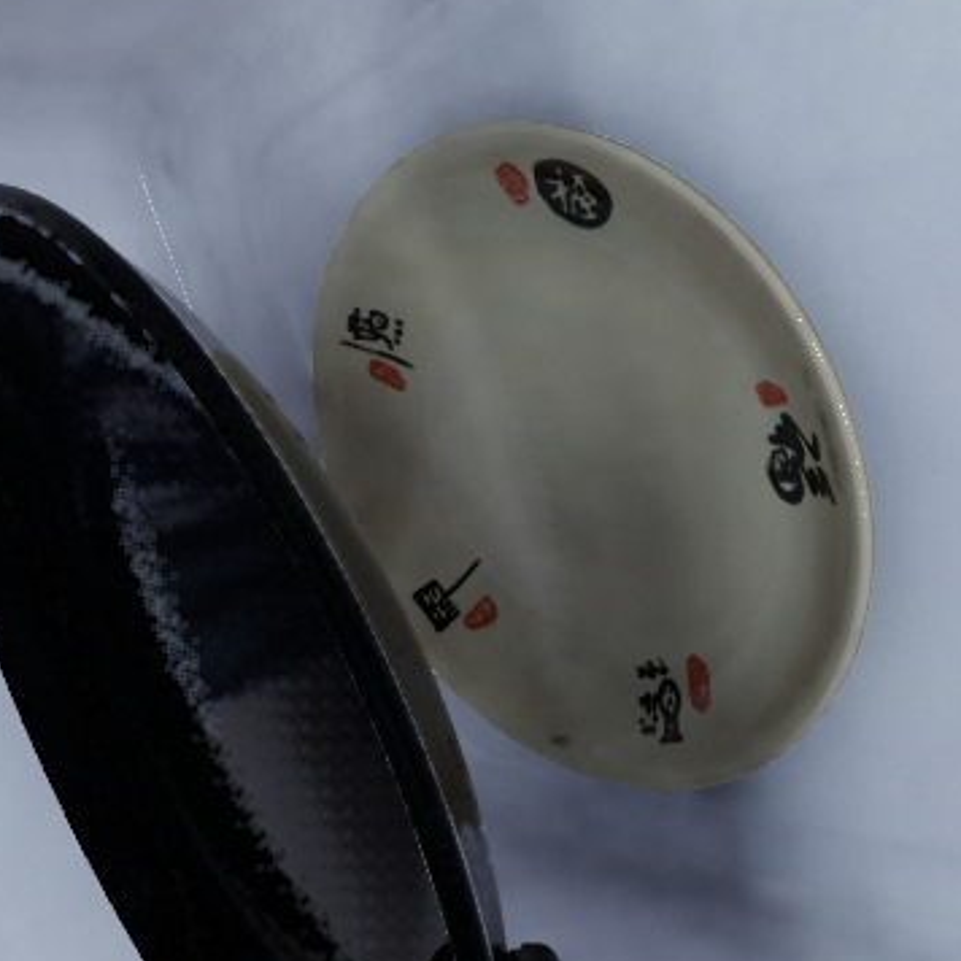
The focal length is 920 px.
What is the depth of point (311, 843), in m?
0.139
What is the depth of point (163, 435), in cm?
12.8
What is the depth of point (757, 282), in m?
0.151
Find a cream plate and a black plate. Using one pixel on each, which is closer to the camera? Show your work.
Cream plate: at (570, 319), depth ≈ 19.9 cm
Black plate: at (282, 886), depth ≈ 15.5 cm
Compare the depths: 15.5 < 19.9
Closer to the camera: black plate
